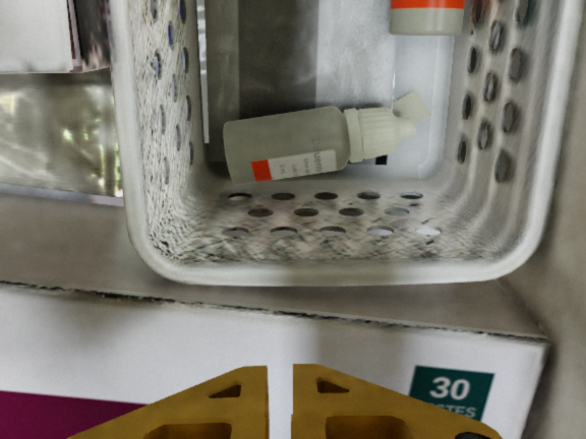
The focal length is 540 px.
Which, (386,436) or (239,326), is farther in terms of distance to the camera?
(239,326)

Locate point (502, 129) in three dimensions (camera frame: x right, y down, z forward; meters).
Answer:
(0.068, -0.029, 0.175)

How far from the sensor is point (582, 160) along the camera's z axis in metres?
0.145

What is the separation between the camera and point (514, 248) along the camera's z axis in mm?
166

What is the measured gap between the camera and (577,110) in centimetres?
14.8

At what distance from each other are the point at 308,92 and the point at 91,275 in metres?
0.101

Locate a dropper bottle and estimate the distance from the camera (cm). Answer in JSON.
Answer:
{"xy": [296, 138], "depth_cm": 18.7}

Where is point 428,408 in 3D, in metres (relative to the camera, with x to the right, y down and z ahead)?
(0.018, 0.025, 0.073)

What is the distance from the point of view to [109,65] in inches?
5.68

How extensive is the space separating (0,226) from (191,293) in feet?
0.265

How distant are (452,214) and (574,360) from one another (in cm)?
6.3

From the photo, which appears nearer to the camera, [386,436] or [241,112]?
[386,436]

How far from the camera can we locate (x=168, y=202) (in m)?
0.178

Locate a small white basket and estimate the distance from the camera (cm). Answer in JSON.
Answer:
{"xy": [160, 220], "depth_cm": 17.1}

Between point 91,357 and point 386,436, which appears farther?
point 91,357

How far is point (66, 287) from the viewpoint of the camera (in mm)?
156

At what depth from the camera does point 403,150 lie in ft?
0.726

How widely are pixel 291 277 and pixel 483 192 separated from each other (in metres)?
0.075

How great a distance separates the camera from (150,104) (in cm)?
15.9
